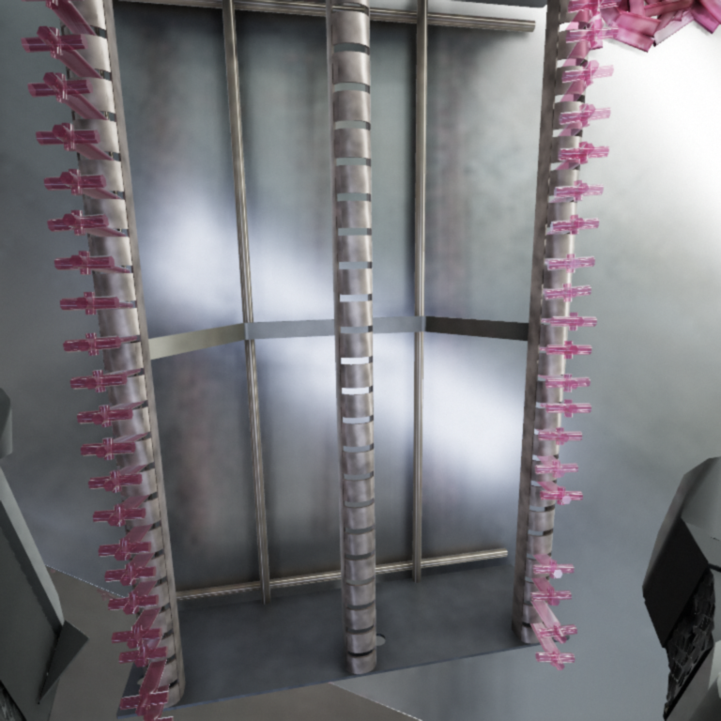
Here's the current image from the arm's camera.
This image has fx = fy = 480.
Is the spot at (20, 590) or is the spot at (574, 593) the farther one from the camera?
The spot at (574, 593) is further.
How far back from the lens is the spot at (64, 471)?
Roughly 23.6 centimetres from the viewpoint.
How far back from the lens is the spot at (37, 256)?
Approximately 21.6 centimetres.
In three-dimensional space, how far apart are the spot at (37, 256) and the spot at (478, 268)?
That's roughly 21.2 centimetres.
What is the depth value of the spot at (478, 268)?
Depth: 25.6 centimetres.
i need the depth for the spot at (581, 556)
It's roughly 30.8 centimetres from the lens.
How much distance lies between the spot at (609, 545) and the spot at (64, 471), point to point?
My estimate is 32.3 centimetres.
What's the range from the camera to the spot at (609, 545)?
Its depth is about 31.0 centimetres.
